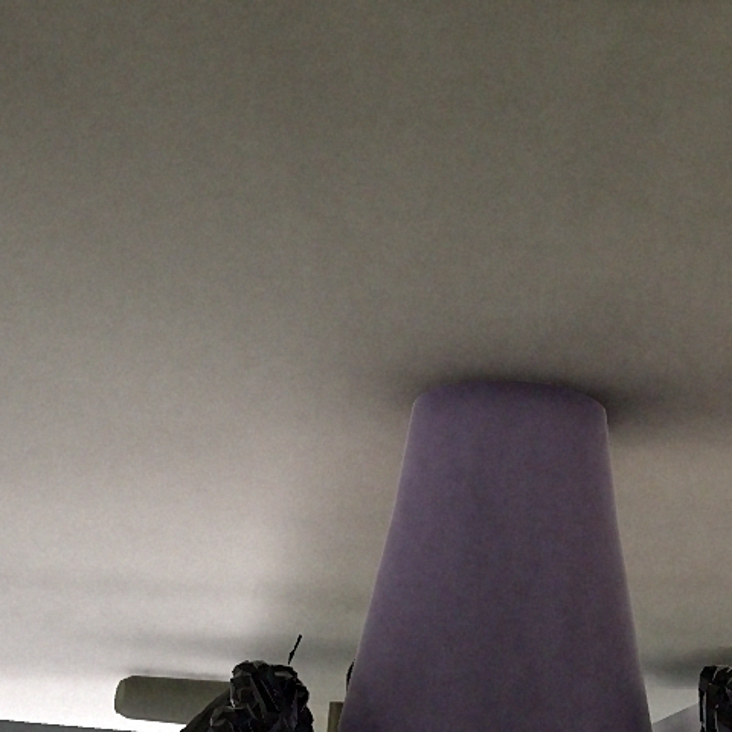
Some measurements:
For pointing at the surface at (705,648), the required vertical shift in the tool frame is down.
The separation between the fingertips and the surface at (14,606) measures 19 centimetres.
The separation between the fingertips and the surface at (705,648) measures 17 centimetres.
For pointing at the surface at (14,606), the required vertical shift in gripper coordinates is down.
